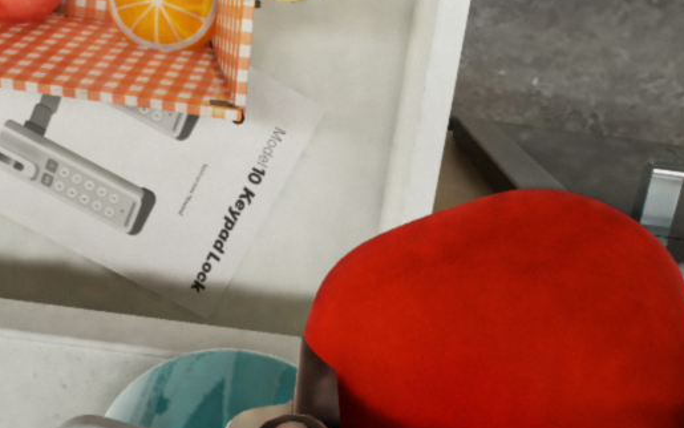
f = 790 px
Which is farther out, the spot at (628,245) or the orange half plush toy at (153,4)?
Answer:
The orange half plush toy at (153,4)
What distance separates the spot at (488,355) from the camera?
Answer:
12.2 cm
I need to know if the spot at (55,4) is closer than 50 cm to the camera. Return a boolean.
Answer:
True
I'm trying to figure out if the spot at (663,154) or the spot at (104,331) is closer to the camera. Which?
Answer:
The spot at (104,331)
